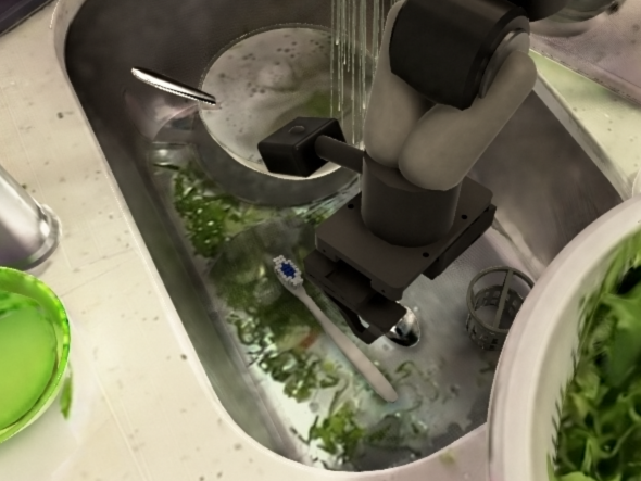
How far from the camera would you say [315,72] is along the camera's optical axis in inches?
23.69

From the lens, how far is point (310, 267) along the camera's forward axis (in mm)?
367

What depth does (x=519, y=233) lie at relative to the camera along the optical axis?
55.0 centimetres

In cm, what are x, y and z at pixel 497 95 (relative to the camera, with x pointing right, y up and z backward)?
(8.5, 7.0, -28.4)

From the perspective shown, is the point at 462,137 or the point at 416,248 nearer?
the point at 462,137

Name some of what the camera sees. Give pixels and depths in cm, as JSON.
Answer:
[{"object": "grey sink strainer basket", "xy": [475, 301], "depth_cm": 48.8}]

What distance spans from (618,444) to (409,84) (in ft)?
0.646

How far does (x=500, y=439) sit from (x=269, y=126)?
0.436 metres

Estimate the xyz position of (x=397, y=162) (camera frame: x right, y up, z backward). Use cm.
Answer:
(4.1, 4.1, -32.1)

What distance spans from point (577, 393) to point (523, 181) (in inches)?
12.53

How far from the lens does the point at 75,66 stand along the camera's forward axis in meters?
0.518

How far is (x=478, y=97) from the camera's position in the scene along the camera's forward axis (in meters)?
0.288

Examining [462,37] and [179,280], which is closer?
[462,37]

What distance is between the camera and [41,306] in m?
0.347

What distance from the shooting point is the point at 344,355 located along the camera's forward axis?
1.688ft

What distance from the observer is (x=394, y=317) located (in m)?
0.350

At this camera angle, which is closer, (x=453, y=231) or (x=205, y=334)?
(x=453, y=231)

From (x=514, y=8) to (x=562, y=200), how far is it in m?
0.225
